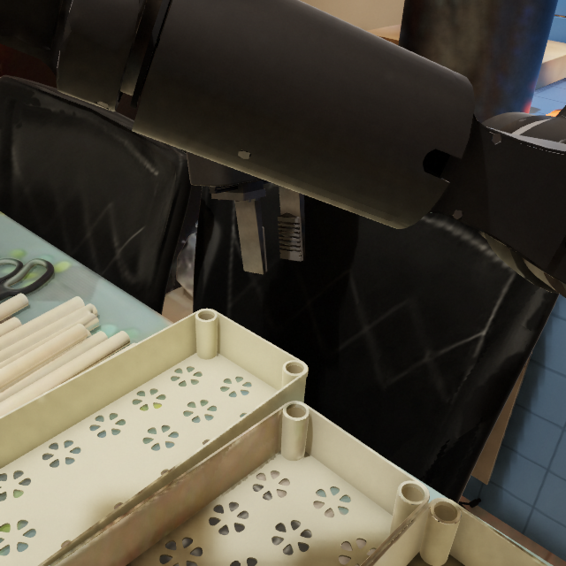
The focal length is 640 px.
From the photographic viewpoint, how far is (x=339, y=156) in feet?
0.676

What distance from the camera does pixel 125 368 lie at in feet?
1.843

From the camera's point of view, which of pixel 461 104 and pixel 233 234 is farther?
pixel 233 234

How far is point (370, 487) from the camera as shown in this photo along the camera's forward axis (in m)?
0.485

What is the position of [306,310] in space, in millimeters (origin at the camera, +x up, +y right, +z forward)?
(-30, 25, 700)

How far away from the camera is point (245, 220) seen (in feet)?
1.724

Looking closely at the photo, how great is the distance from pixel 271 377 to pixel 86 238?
1.199 ft

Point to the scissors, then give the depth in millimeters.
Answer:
[6,293], 694 millimeters

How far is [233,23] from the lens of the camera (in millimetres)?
188

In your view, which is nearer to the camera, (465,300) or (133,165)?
(465,300)

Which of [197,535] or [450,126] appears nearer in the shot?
[450,126]

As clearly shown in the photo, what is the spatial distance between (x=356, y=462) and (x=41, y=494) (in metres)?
0.237

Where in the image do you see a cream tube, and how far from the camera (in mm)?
(72,337), 604 mm

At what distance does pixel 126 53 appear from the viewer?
188mm

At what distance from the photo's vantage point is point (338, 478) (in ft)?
1.662

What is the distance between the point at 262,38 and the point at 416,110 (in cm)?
5.4

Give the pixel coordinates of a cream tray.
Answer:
(391,496)

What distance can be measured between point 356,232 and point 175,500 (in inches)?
12.67

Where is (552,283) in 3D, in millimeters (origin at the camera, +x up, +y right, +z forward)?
(0, 126, 301)

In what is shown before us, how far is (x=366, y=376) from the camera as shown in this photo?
2.193 feet
